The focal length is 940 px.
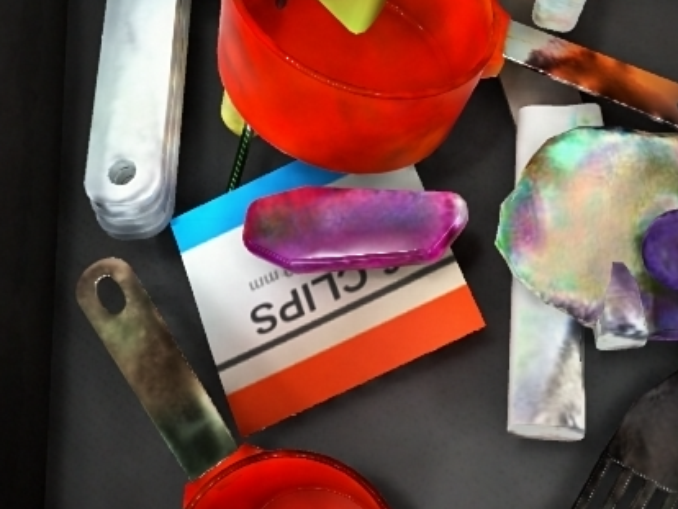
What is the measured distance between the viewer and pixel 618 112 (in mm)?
276

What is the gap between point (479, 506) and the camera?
0.822 feet

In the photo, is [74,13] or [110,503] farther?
[74,13]

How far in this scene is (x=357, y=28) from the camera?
0.282 meters

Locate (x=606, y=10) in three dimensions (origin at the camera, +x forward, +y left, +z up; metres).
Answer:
(0.286, -0.081, 0.074)

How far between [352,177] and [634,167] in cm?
7.6

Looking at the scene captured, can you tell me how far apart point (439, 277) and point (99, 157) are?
0.100m

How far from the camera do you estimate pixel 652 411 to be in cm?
24.3

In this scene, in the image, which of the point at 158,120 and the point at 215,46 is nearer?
the point at 158,120

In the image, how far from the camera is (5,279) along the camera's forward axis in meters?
0.261

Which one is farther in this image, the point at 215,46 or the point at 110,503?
the point at 215,46

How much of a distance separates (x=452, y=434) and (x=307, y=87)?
0.335 ft

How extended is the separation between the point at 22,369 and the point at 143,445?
40 millimetres

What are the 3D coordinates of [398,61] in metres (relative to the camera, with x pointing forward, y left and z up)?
(0.280, -0.018, 0.057)

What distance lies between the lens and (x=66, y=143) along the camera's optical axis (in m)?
0.304

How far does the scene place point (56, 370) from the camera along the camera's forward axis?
28.2cm

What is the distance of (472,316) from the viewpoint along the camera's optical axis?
0.249 meters
